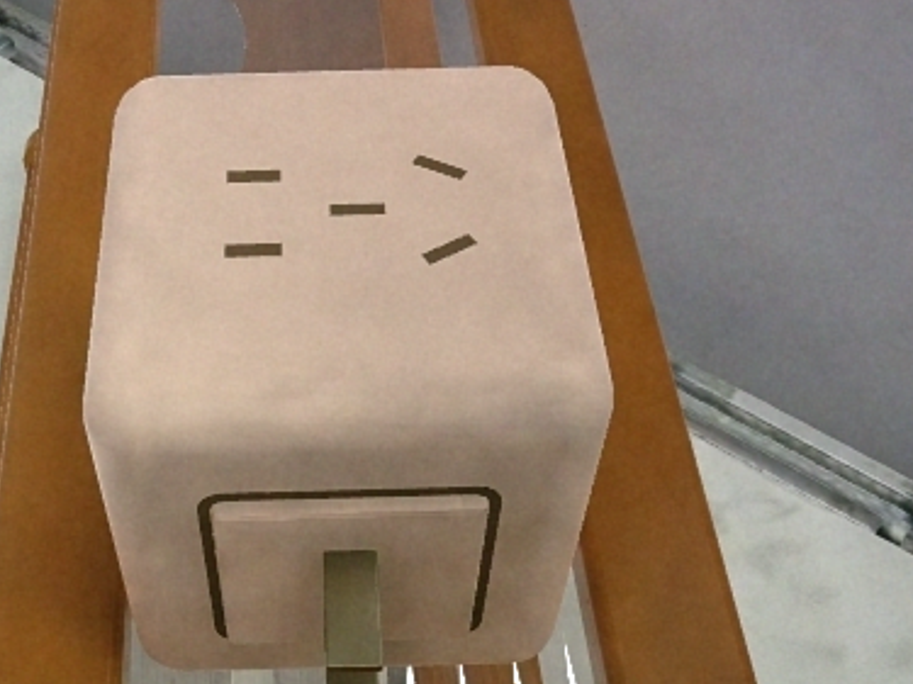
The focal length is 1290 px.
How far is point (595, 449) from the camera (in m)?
0.140
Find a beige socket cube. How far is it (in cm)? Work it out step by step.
Location: (261, 485)
Endpoints: (82, 405), (613, 390)
Size in pixels = sqrt((613 - 82)**2 + (405 - 390)**2) = 531 px
Real size ~ 5.5 cm
Depth = focal length * real size / size in pixels = 1290 * 5.5 / 531 = 13.4 cm
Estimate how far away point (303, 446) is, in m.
0.136
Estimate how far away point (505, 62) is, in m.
0.256
